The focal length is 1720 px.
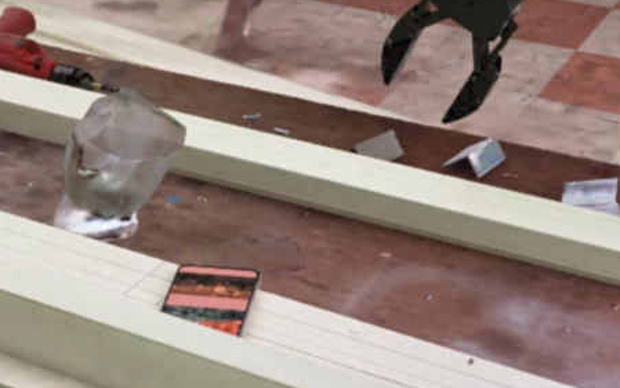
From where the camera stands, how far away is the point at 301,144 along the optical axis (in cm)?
177.7

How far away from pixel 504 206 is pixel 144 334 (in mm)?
471

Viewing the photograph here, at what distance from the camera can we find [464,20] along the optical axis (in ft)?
5.655

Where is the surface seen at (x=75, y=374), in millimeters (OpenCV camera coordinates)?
(-190, 146, 1383)

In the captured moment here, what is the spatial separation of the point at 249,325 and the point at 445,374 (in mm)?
179

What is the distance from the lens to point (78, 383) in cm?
138.4

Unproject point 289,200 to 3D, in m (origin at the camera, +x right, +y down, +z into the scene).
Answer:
(-0.021, 0.007, 1.742)

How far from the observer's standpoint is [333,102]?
377.6 cm

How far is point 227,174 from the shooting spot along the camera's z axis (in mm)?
1765

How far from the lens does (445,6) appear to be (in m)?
1.726

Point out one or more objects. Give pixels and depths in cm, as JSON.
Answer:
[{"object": "long cream-white beam", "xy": [218, 153], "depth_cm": 175.9}]

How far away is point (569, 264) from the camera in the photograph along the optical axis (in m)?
1.618

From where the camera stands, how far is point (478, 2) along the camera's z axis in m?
1.709
